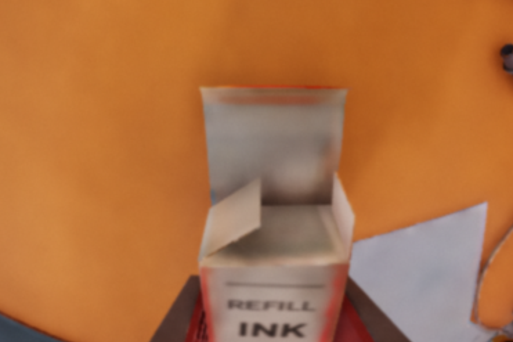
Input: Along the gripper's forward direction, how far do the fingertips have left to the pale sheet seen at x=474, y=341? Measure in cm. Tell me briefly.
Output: That'd be 9.9 centimetres.
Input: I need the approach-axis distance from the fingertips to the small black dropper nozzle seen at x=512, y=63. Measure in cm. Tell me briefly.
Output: Around 2.1 centimetres forward.
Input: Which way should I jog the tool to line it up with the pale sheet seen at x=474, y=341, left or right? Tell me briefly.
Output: Looks like right.
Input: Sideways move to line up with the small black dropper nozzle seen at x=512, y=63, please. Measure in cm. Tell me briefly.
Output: Best guess: 11.8 centimetres right.
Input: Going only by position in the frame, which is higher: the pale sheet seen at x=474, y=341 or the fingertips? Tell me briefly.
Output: The fingertips are higher in the frame.
